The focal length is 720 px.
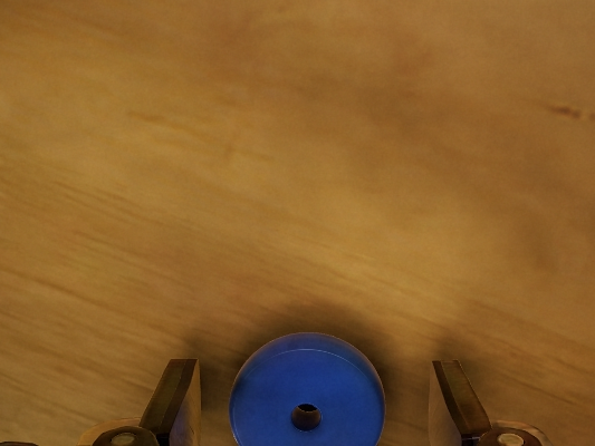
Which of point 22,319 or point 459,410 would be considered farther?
point 22,319

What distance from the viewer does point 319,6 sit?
16.4 cm

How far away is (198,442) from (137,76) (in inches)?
3.51

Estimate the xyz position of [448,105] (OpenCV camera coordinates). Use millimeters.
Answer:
(35, -27, 168)

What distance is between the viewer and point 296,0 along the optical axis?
16.4 cm

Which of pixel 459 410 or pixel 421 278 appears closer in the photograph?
pixel 459 410

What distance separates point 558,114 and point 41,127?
4.77 inches

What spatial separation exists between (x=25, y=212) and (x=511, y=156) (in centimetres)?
11.7

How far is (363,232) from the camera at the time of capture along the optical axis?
0.17 m

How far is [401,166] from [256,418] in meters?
0.07

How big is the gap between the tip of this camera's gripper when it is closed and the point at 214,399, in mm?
26

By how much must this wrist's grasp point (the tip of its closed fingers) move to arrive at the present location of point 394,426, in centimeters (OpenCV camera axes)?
(2.1, 1.0, 0.2)

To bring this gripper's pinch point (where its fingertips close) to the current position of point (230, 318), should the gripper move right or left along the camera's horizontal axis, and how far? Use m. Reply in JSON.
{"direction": "left", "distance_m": 0.021}

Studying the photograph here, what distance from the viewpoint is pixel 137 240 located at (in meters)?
0.18

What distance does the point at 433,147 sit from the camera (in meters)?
0.17

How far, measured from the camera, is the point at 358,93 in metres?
0.17

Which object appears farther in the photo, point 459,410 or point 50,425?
point 50,425

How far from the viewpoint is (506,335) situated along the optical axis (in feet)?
0.59

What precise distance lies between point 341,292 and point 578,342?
0.201 feet

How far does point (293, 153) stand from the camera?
171 mm

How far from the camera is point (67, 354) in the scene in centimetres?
18.4

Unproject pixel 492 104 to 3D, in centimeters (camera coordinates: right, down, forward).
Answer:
(4.5, -2.8, 16.8)

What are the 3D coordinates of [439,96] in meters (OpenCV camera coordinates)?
(0.033, -0.029, 0.168)

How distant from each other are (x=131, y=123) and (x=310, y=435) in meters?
0.09
